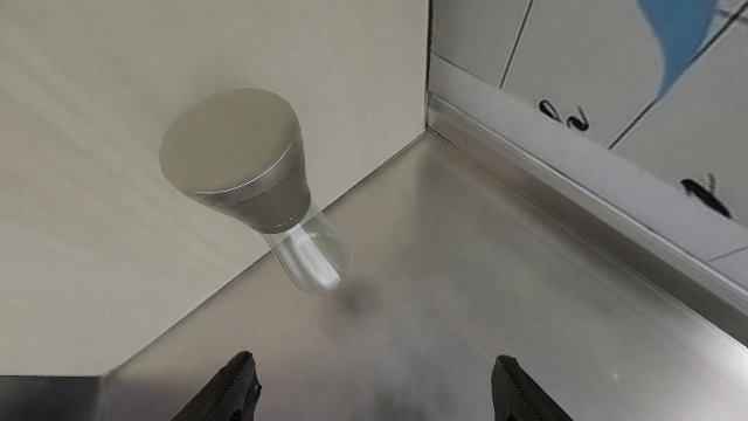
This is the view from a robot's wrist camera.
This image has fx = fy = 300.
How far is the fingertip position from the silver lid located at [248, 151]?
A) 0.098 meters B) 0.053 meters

A

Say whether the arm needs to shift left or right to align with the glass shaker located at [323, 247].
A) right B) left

B

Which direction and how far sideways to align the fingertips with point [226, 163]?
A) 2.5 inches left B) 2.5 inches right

A

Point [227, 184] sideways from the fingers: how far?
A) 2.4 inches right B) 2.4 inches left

B

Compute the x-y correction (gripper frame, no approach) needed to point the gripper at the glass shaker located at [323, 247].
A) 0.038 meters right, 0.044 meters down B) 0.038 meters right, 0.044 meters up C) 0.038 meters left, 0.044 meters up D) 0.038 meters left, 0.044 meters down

D

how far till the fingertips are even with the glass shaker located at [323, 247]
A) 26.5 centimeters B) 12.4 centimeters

B

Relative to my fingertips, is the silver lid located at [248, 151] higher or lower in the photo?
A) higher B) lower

A

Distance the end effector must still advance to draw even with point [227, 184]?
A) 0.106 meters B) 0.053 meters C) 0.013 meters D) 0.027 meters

B

